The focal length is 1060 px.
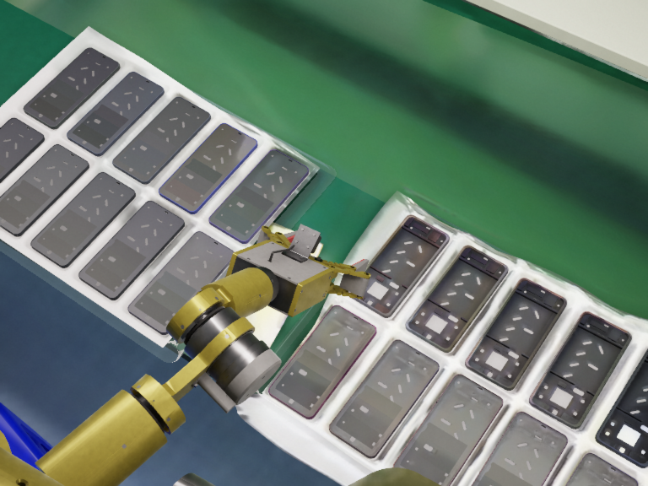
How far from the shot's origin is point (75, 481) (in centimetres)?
94.6

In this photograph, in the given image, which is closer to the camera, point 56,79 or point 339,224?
point 339,224

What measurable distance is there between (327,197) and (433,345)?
30.0 cm

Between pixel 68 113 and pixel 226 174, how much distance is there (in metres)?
0.293

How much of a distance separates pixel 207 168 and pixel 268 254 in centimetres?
44.4

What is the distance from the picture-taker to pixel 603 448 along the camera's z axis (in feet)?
4.467

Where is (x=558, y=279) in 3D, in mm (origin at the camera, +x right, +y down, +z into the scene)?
(328, 51, 1486)

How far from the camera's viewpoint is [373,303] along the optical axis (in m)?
1.497

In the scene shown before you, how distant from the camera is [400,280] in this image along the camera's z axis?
1.513 m

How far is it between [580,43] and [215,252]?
63.9 cm

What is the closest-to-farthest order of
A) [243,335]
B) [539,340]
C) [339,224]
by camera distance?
[243,335] → [539,340] → [339,224]

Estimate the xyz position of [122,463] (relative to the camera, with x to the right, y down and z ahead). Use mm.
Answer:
(-183, 201, 967)

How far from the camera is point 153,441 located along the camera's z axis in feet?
3.224

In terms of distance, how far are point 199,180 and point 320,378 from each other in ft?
1.256

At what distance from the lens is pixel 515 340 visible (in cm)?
145.0

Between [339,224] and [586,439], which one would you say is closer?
[586,439]

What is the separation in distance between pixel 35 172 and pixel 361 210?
0.510 m

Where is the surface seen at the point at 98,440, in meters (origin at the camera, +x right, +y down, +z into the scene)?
(-0.205, 0.179, 0.962)

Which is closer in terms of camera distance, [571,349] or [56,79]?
[571,349]

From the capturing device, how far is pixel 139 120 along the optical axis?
168.9cm

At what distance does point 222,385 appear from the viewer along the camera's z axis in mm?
1022

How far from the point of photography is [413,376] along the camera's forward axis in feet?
4.677

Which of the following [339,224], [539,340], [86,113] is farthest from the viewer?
[86,113]
